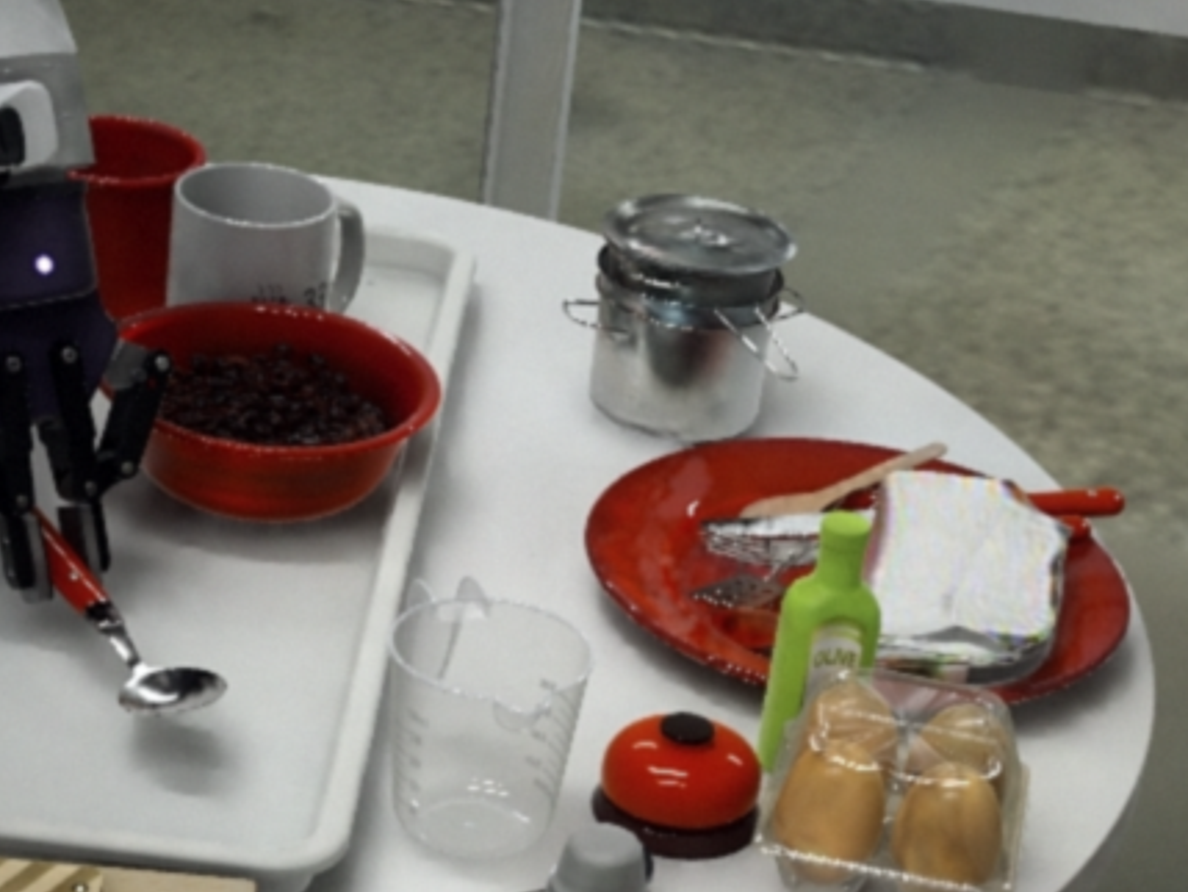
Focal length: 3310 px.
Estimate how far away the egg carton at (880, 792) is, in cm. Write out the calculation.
Physical size ≈ 10.6 cm
Edges: (770, 770), (1026, 821)
Apparent size = sqrt((1026 - 770)^2 + (821 - 770)^2) = 261 px
Distance from the camera = focal length * physical size / apparent size = 3310 * 10.6 / 261 = 134.4 cm
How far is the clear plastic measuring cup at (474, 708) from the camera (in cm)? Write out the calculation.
Physical size ≈ 10.7 cm
Edges: (437, 849), (504, 598)
Apparent size = sqrt((504 - 437)^2 + (849 - 598)^2) = 260 px
Distance from the camera = focal length * physical size / apparent size = 3310 * 10.7 / 260 = 136.2 cm
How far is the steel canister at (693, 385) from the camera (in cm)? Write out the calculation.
Physical size ≈ 9.2 cm
Edges: (592, 341), (755, 412)
Apparent size = sqrt((755 - 592)^2 + (412 - 341)^2) = 178 px
Distance from the camera = focal length * physical size / apparent size = 3310 * 9.2 / 178 = 171.1 cm
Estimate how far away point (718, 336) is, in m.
1.659
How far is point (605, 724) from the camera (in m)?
1.432
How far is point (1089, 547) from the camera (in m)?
1.593
